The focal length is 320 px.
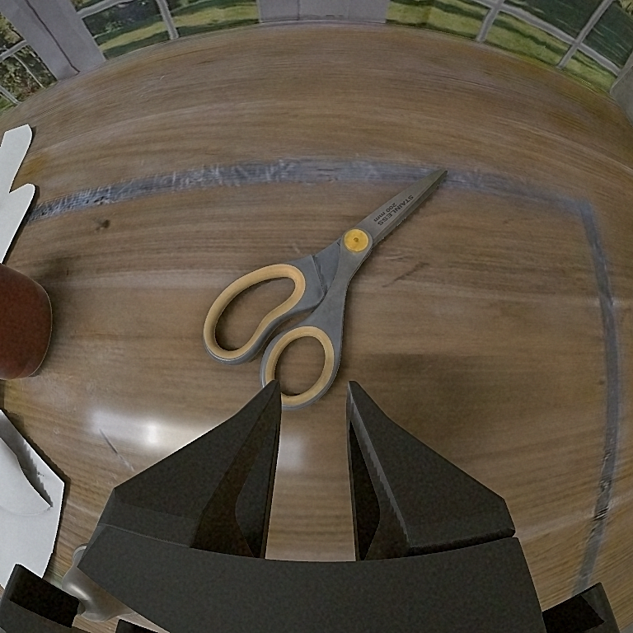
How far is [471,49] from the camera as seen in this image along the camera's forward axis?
25.0cm

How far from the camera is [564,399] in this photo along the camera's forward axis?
17.0 cm

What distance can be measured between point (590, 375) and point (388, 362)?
0.543 ft

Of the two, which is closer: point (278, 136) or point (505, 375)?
point (505, 375)

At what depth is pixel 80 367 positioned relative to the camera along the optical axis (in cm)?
18.5

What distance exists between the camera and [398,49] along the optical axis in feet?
0.805

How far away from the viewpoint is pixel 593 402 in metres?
0.168

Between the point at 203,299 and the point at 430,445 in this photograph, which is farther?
the point at 203,299

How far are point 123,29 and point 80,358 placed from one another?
41.7 centimetres

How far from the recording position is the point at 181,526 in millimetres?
37

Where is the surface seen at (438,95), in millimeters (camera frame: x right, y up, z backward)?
(113, 205, -228)

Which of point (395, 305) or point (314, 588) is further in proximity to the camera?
point (395, 305)

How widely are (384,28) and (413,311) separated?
34.6cm

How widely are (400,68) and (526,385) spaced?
11.88 inches

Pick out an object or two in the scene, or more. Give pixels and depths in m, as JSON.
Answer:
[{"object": "grey scissors", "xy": [325, 292], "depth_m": 0.184}]

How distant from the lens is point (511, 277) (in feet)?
0.621

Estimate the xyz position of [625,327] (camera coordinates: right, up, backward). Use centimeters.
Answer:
(26.3, -0.9, -17.8)

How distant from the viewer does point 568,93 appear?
23.8 cm
